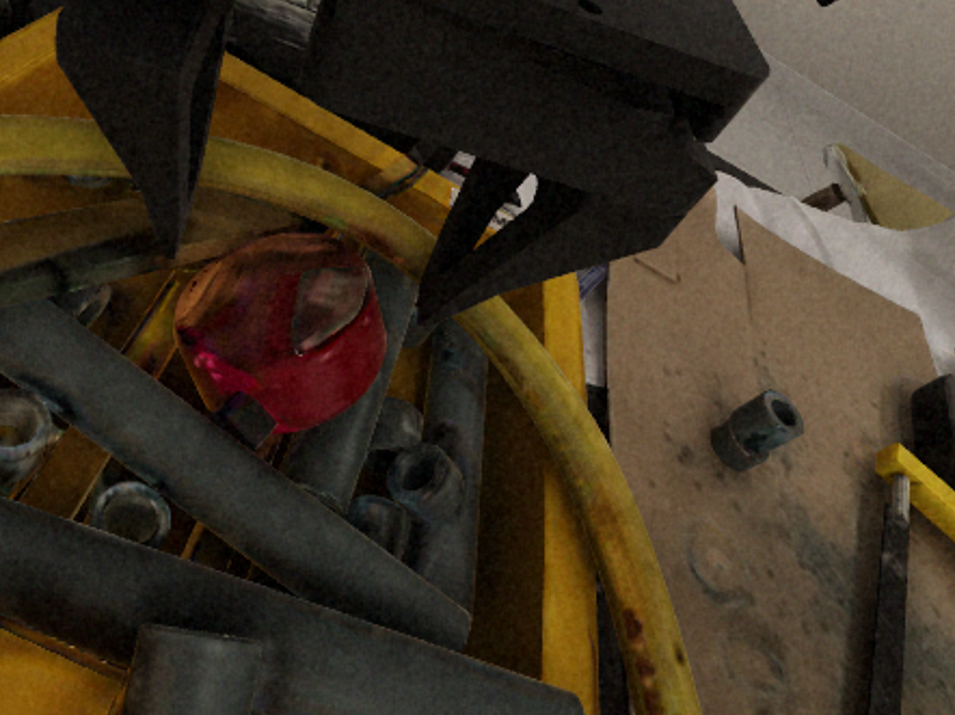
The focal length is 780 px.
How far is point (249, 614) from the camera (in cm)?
14.1
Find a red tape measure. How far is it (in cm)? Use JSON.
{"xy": [264, 303], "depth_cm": 19.7}
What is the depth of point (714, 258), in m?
0.38
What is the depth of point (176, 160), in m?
0.14
